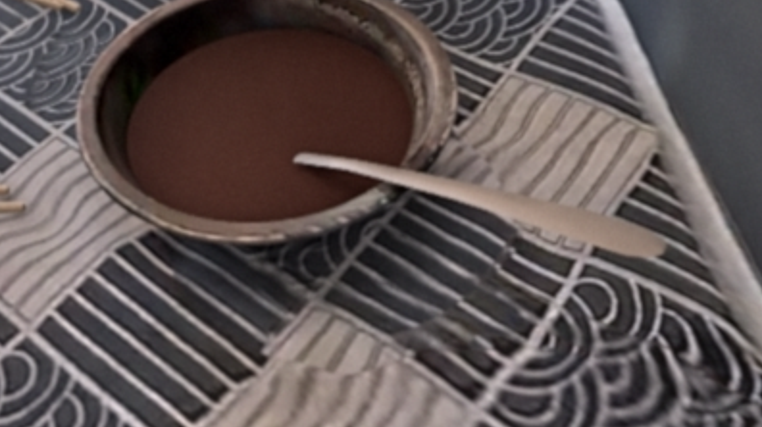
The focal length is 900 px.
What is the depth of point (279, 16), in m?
0.423
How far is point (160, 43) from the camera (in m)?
0.408
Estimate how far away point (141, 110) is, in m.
0.393
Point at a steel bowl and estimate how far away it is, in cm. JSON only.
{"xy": [304, 64], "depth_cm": 40.6}
